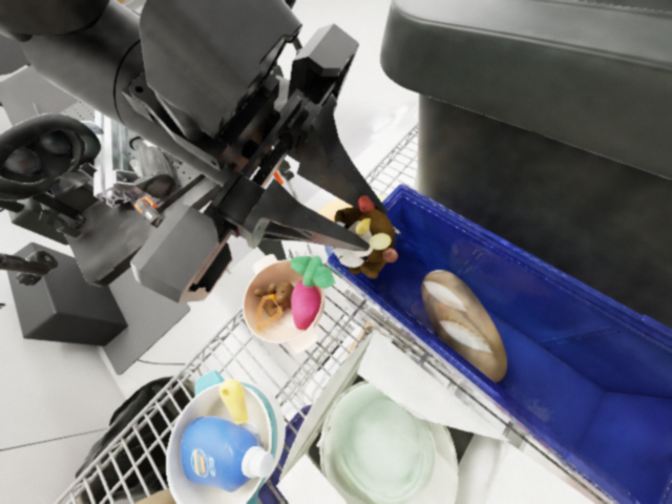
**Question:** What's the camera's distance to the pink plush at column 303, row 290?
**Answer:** Estimated at 34.2cm.

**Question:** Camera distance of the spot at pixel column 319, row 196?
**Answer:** It's 142.9cm away.

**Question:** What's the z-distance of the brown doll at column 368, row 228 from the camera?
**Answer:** I'd estimate 15.9cm.

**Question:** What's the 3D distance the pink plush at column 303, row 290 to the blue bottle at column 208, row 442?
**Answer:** It's about 19.7cm.

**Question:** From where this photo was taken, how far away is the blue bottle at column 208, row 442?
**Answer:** Somewhere near 27.1cm.

